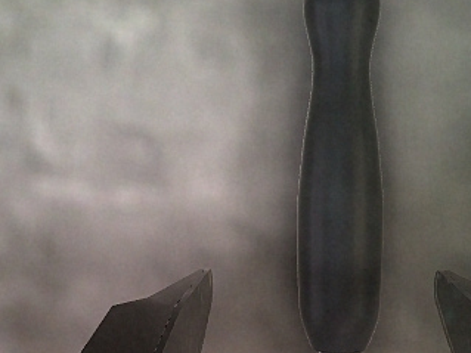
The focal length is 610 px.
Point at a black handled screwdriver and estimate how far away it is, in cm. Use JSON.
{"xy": [341, 30], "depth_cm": 13.9}
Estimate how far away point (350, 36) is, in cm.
14.0
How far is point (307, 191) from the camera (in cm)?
14.7
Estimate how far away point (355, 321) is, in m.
0.15
